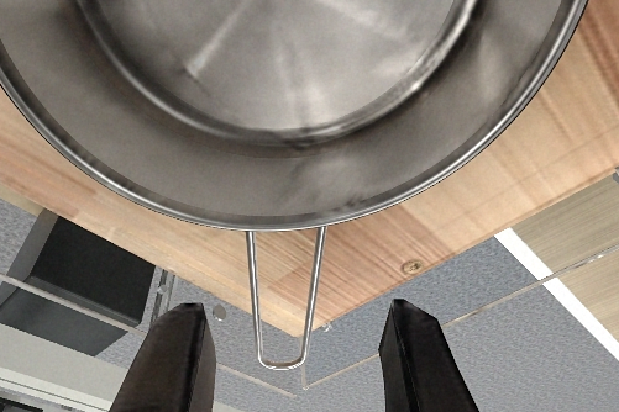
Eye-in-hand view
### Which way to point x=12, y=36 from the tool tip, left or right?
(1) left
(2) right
1

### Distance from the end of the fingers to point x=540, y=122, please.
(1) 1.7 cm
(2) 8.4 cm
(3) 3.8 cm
2

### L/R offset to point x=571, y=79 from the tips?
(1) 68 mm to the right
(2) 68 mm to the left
1

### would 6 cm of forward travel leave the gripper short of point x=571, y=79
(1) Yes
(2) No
2

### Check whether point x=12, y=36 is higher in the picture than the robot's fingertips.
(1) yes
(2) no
1

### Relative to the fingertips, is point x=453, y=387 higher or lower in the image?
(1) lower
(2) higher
1

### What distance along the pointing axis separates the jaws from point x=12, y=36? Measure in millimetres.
17 mm

